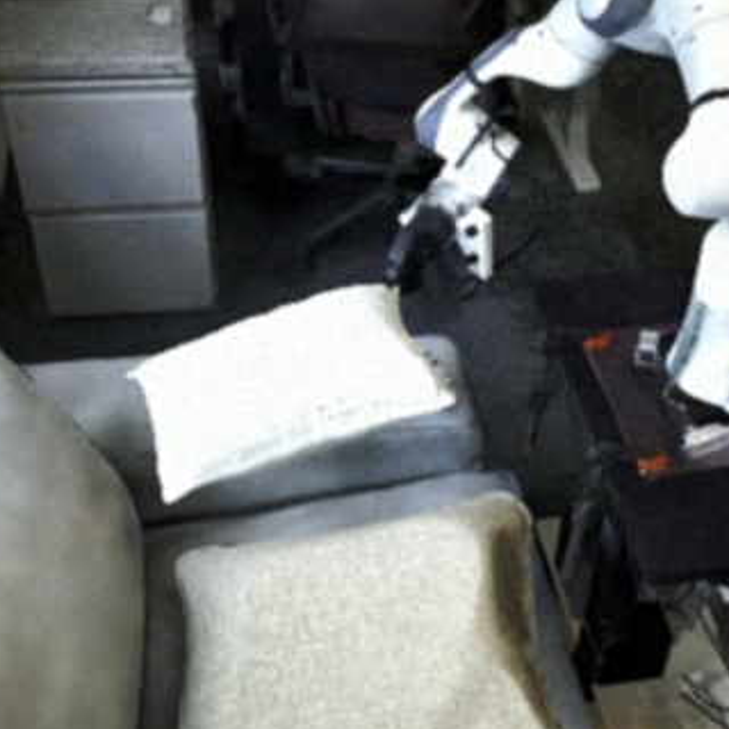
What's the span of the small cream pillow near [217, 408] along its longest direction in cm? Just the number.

37

